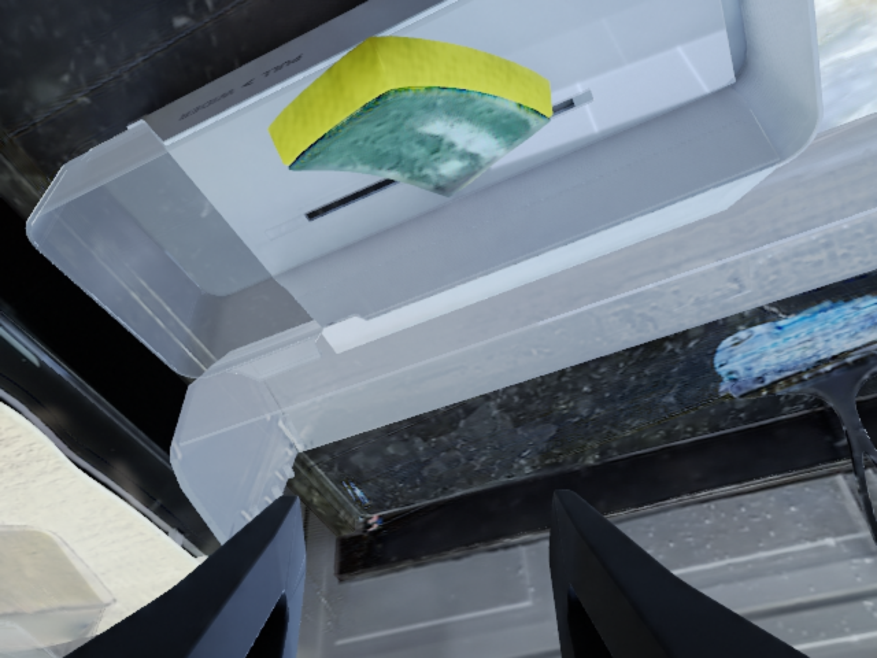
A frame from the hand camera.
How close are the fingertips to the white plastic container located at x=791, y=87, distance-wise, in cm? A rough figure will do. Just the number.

30

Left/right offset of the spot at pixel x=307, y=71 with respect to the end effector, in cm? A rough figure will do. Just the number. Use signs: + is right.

-5

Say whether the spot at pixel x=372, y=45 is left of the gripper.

yes

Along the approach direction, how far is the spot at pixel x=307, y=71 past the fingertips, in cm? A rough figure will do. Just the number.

21

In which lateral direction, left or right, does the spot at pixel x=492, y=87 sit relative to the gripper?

right

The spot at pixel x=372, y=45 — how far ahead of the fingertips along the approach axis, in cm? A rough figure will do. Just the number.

20

